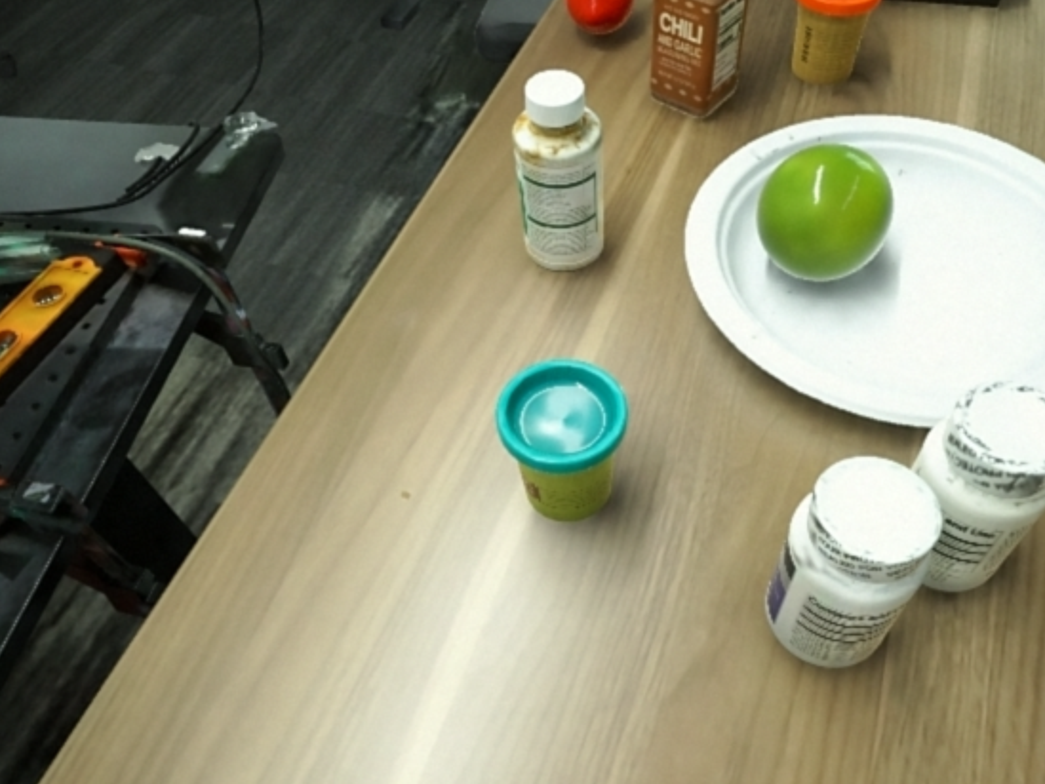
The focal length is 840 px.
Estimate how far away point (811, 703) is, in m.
0.31
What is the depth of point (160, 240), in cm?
64.3
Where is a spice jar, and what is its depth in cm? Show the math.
Location: (707, 73)
Endpoints: (653, 27), (743, 35)
Apparent span = √((743 - 653)² + (35 - 27)²) = 90 px
True span ≈ 5.4 cm
Distance = focal length × true span / apparent span = 840 × 5.4 / 90 = 50.4 cm
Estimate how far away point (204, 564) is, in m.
0.35
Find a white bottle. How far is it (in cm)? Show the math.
Location: (575, 172)
Endpoints: (519, 194), (603, 187)
Apparent span = √((603 - 519)² + (194 - 187)²) = 84 px
True span ≈ 4.1 cm
Distance = focal length × true span / apparent span = 840 × 4.1 / 84 = 41.0 cm
